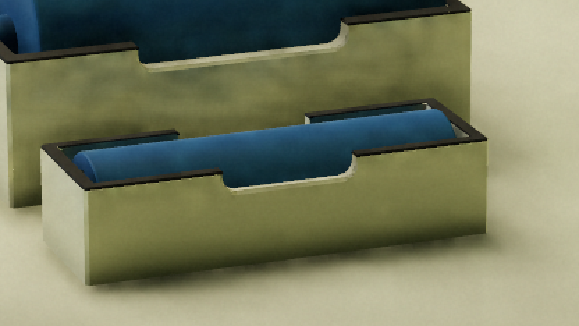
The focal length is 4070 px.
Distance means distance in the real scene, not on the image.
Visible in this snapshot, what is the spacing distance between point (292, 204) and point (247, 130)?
3.2 cm

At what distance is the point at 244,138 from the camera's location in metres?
0.521

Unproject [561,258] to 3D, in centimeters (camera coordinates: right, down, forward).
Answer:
(3.5, 1.2, 52.0)

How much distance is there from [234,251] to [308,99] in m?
0.040

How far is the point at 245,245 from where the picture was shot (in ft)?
1.696

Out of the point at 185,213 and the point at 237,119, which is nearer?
the point at 185,213

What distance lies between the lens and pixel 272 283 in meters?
0.511

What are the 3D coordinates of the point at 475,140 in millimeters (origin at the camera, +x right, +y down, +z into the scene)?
(24, -3, 524)

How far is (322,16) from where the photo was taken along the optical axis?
55.1 centimetres

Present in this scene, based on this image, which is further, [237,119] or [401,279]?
[237,119]

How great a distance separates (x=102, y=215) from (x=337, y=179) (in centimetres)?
3.2

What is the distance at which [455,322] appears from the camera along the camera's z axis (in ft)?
1.634

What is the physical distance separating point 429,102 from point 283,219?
0.033 metres

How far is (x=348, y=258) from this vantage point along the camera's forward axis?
0.520m

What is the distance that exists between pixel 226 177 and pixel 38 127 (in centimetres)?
3.3

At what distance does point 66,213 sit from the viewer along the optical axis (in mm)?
515

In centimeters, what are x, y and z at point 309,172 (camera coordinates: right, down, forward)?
(0.3, 0.1, 52.0)

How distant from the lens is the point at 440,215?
1.724 ft

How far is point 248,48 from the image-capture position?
0.548 meters

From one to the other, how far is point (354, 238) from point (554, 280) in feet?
0.090
